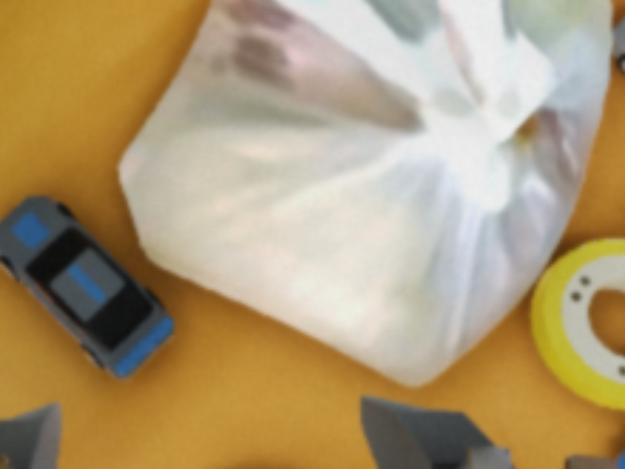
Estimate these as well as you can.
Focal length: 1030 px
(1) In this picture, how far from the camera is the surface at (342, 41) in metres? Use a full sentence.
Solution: The distance from the camera to the surface at (342, 41) is 0.329 metres.
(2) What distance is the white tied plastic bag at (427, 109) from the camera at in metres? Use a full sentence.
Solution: The depth of the white tied plastic bag at (427, 109) is 0.307 metres.
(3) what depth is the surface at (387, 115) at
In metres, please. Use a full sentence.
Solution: The range from the camera to the surface at (387, 115) is 0.311 metres.
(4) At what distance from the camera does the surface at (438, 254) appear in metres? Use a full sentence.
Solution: The surface at (438, 254) is at a depth of 0.314 metres.
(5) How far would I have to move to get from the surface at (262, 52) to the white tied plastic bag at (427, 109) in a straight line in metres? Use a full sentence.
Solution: The estimated distance from the white tied plastic bag at (427, 109) to the surface at (262, 52) is 0.061 metres.
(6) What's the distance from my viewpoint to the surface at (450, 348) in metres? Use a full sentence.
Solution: The surface at (450, 348) lies at roughly 0.333 metres from the camera.
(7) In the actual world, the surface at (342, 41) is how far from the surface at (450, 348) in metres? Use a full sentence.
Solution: The real-world distance between the surface at (342, 41) and the surface at (450, 348) is approximately 0.099 metres.
